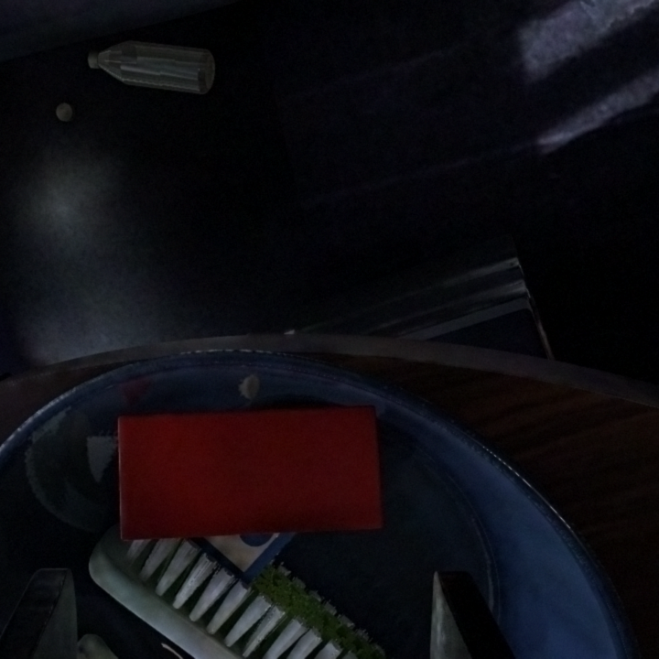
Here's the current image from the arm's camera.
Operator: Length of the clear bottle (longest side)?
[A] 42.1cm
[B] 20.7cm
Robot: B
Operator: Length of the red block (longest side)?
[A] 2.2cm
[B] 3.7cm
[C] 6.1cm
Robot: C
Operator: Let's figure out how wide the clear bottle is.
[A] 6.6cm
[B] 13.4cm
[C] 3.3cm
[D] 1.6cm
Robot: A
